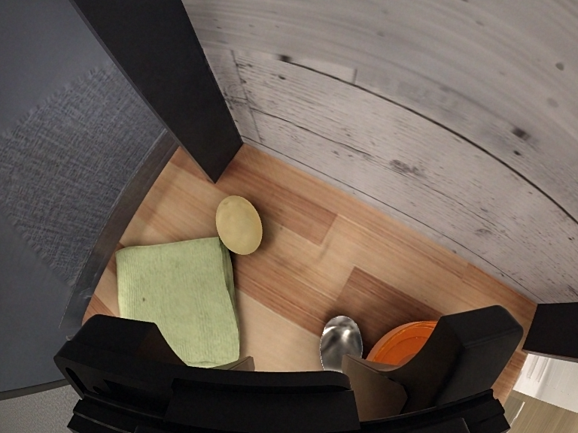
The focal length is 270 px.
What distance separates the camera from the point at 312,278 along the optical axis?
0.199 m

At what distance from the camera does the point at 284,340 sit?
0.188 meters

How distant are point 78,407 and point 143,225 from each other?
21.5 centimetres

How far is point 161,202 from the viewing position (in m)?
0.227

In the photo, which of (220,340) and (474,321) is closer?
(474,321)

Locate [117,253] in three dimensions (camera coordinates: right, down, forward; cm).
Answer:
(-15.5, 3.4, 20.8)

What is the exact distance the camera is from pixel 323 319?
19.0cm

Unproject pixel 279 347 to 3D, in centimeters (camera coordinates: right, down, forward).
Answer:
(-0.7, 9.9, 18.7)

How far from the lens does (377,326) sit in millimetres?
184

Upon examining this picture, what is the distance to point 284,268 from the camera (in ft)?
0.665

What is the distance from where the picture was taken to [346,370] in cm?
13.0

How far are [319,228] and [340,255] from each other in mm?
27

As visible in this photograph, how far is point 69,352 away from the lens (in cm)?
3.6

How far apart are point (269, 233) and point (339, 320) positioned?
86 mm

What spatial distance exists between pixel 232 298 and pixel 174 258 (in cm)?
5.8

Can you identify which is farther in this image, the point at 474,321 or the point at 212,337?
the point at 212,337
